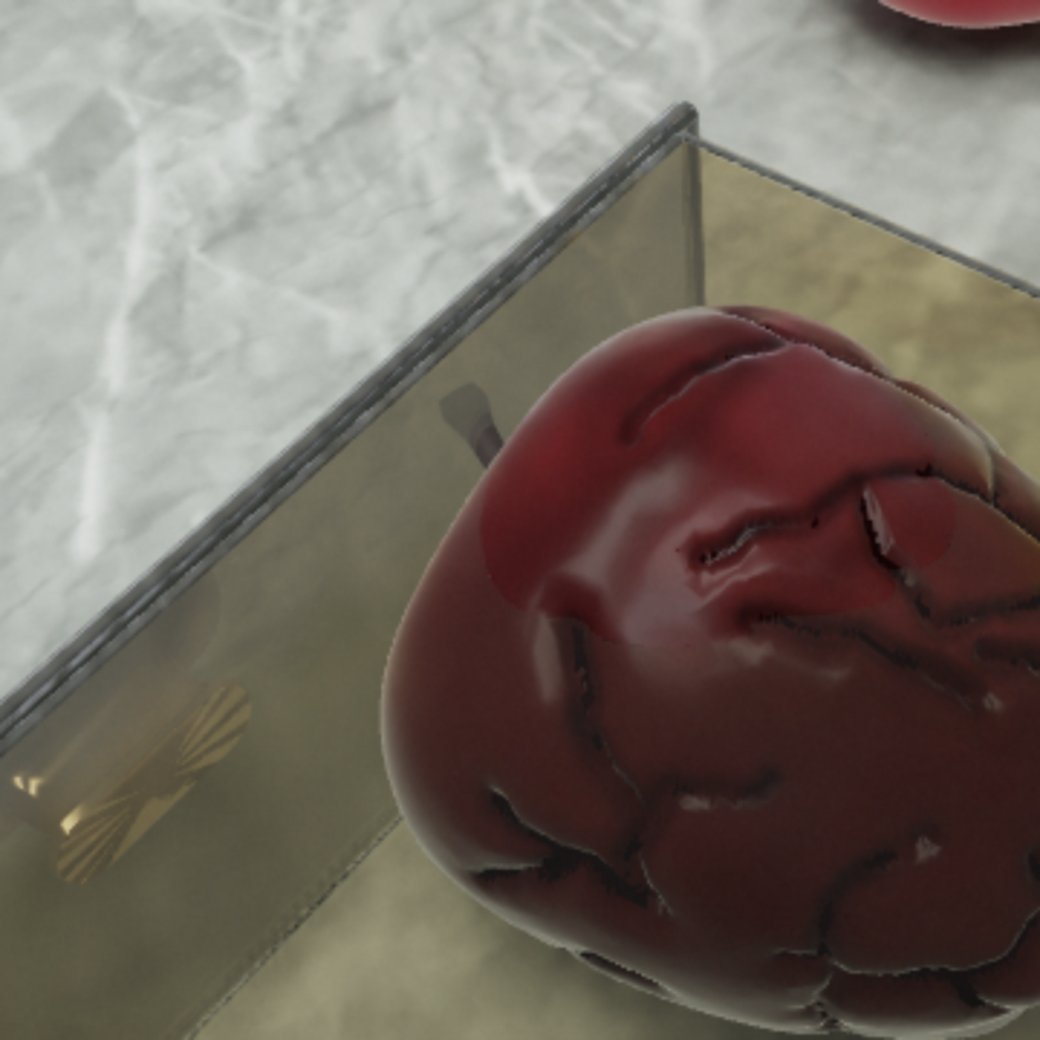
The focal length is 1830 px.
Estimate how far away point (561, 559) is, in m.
0.15
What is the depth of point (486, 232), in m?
0.27
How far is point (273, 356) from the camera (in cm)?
25.6
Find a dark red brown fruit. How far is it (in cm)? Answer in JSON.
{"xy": [717, 509], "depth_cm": 14.6}
